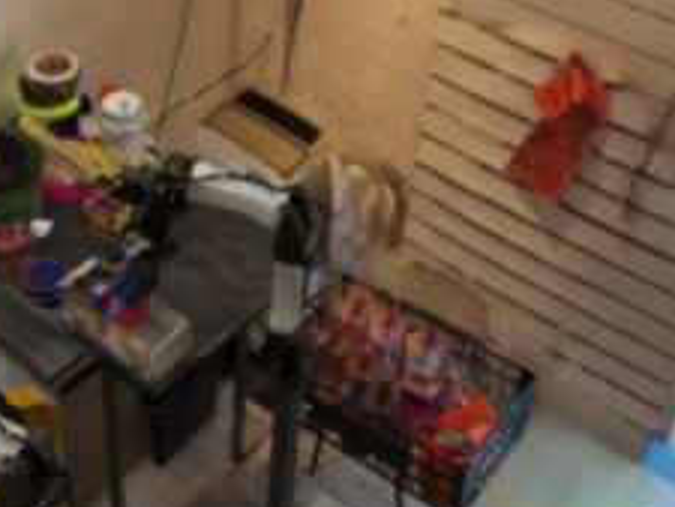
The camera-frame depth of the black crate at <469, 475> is two hundred sixty-four centimetres.
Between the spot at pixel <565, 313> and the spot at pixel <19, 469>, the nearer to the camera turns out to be the spot at pixel <19, 469>.
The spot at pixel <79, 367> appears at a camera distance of two hundred seventy centimetres.
